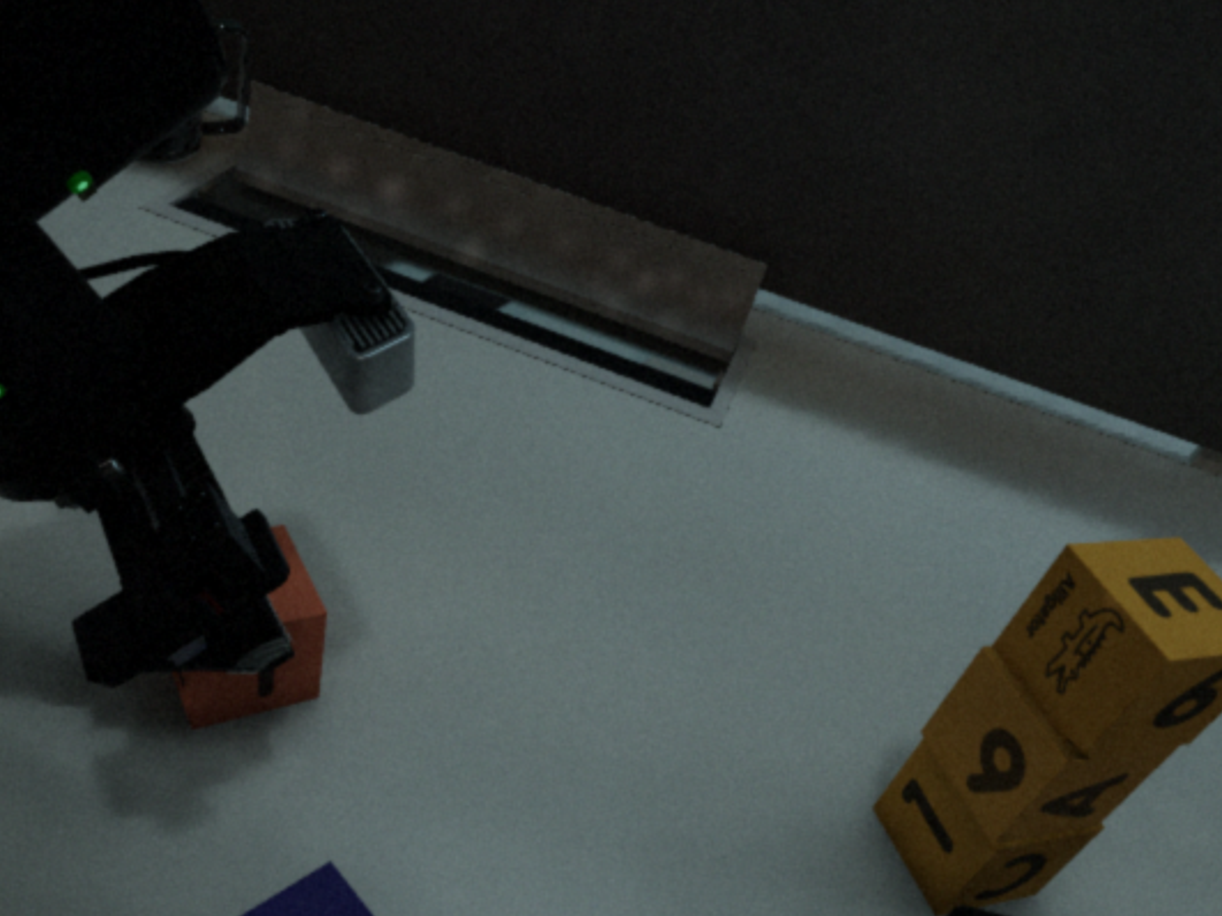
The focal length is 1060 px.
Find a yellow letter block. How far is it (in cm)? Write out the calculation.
Location: (1126, 661)
Endpoints: (1049, 566), (1208, 724)
Span in pixels = √((1208 − 1049)² + (724 − 566)²) = 224 px
Real span ≈ 7.2 cm
Distance from the camera = focal length × real span / span in pixels = 1060 × 7.2 / 224 = 34.1 cm
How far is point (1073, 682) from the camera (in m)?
0.338
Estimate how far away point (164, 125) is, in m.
0.257
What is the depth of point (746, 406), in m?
0.638
